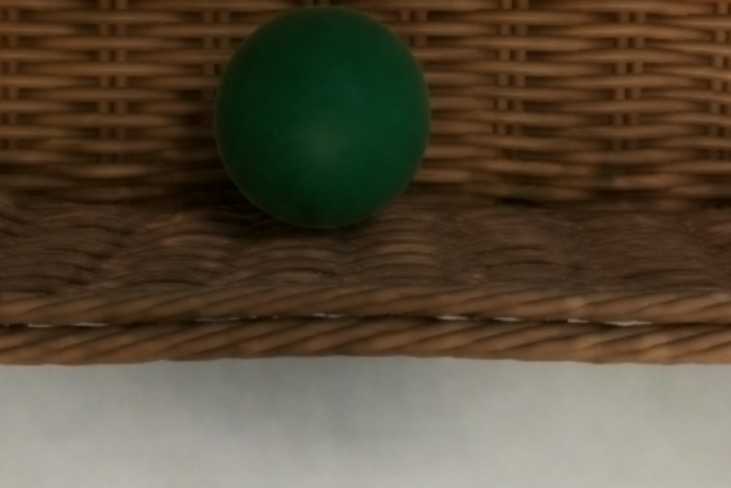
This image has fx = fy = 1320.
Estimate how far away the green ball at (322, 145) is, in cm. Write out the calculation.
Real size ≈ 4.3 cm
Endpoints: (322, 6), (322, 227)
Size in the image = 227 - 6 = 221 px
Distance from the camera = focal length × real size / size in the image = 1320 × 4.3 / 221 = 25.7 cm
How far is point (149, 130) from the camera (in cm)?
29.5
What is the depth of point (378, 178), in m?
0.26
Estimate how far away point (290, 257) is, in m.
0.27
